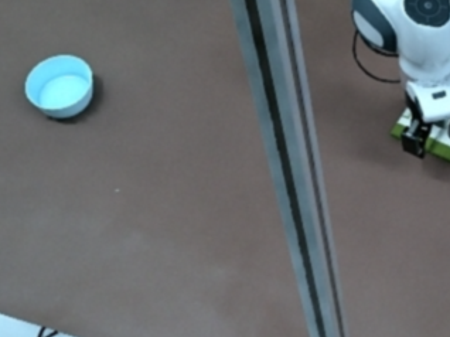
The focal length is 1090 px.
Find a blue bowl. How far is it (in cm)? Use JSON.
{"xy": [51, 82], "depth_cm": 200.5}
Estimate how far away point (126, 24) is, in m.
2.08
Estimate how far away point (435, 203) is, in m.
1.83
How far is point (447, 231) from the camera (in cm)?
179.8
